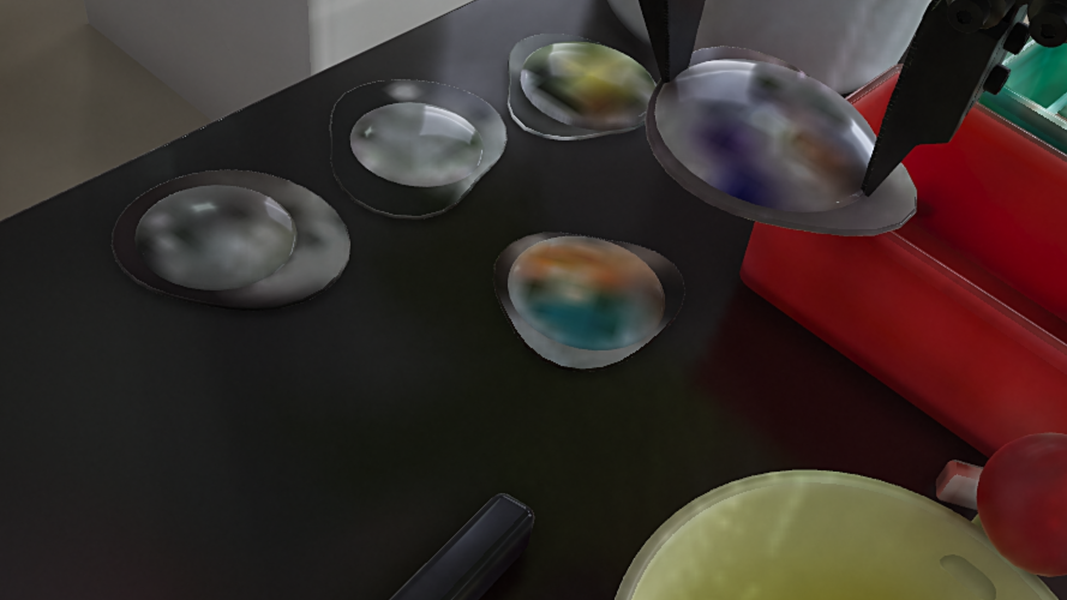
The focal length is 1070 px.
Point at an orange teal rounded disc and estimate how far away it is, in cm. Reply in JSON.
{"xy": [601, 324], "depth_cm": 35.5}
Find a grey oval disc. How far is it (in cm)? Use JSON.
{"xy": [256, 246], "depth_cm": 34.8}
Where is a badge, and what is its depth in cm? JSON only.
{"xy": [743, 142], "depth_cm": 22.8}
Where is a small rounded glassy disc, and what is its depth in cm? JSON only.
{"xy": [541, 73], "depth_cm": 43.7}
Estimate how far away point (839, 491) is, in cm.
21.7
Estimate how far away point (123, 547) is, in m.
0.277
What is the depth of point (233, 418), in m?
0.309
